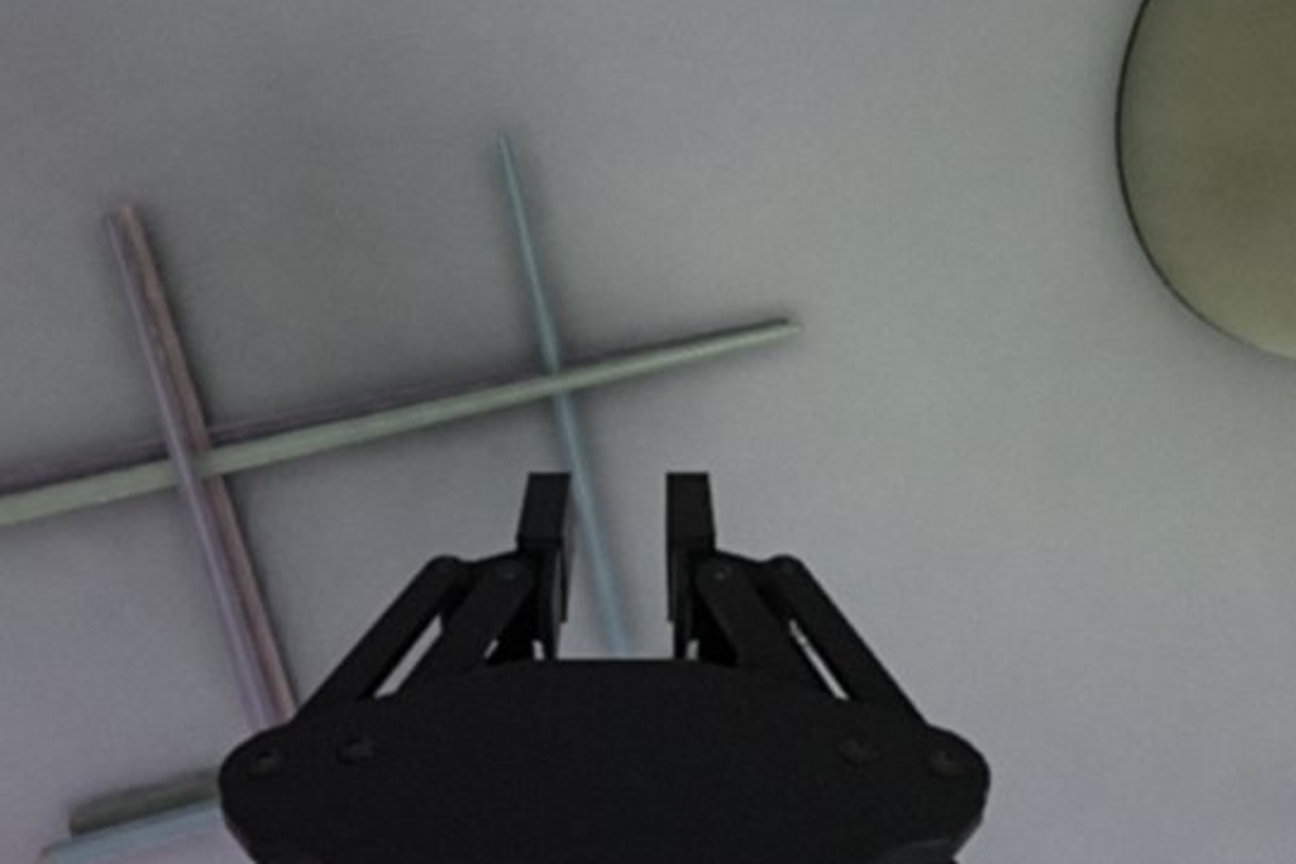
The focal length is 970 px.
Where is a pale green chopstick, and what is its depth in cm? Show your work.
Location: (235, 459)
Opposite edges: (196, 466), (804, 328)
Span in the image = √((804 - 196)² + (466 - 328)²) = 623 px
Physical span ≈ 17.1 cm
Distance from the camera = focal length · physical span / span in the image = 970 · 17.1 / 623 = 26.6 cm
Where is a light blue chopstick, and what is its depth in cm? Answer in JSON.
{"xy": [574, 435], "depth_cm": 28.1}
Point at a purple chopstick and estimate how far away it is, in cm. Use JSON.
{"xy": [153, 373], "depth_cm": 25.1}
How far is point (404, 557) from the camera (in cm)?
29.2
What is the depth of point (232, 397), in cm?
27.6
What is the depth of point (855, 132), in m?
0.283
